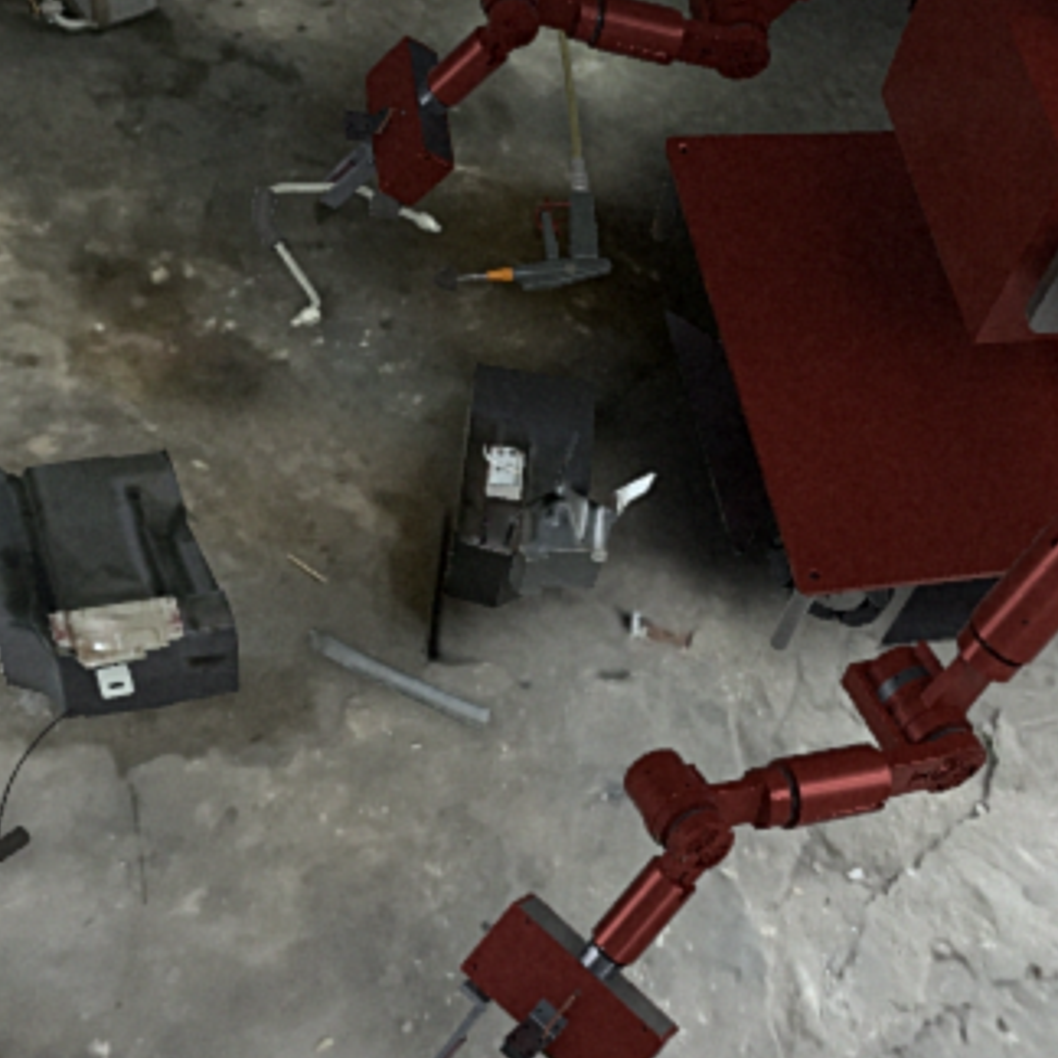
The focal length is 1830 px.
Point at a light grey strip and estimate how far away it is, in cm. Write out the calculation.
Location: (377, 674)
Edge pixels: (307, 637), (485, 721)
Apparent size = sqrt((485 - 307)^2 + (721 - 637)^2) = 197 px
True size ≈ 20.0 cm
Depth = focal length * true size / apparent size = 1830 * 20.0 / 197 = 185.8 cm
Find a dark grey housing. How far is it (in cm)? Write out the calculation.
Location: (76, 543)
Edge pixels: (71, 461), (134, 711)
Apparent size = sqrt((134 - 71)^2 + (711 - 461)^2) = 258 px
True size ≈ 25.0 cm
Depth = focal length * true size / apparent size = 1830 * 25.0 / 258 = 177.3 cm
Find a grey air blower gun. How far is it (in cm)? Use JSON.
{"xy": [553, 269], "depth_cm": 213.8}
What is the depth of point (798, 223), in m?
1.934
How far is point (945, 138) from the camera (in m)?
1.655
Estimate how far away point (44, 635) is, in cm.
168.1
